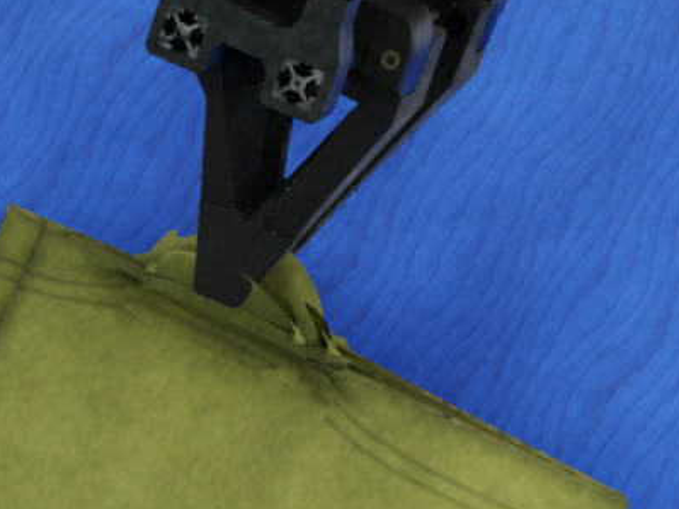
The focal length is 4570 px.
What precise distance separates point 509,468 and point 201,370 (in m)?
0.082

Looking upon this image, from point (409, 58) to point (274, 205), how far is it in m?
0.062

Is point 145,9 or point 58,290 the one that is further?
point 145,9

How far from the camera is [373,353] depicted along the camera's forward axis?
1175 mm

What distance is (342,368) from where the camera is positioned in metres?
1.130

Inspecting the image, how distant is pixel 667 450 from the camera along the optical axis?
45.81 inches

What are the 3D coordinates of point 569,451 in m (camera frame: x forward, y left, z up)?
(1.163, -0.058, -0.050)

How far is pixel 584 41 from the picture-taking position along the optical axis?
4.003 ft

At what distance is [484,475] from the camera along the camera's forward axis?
1.120 m

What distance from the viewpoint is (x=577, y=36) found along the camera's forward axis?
4.006 feet

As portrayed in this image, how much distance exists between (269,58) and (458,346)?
0.511 ft

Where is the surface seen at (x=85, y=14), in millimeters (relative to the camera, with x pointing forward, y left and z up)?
(1222, 68, 64)

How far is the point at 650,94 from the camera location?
47.75 inches

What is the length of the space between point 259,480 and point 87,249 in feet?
0.241

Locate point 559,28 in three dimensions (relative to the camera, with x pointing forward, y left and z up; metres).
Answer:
(1.222, -0.059, 0.060)

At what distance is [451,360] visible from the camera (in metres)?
1.175

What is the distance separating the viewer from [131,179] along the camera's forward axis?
1.198 metres

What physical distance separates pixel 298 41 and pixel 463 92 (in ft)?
0.577

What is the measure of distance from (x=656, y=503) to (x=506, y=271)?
7.5 cm
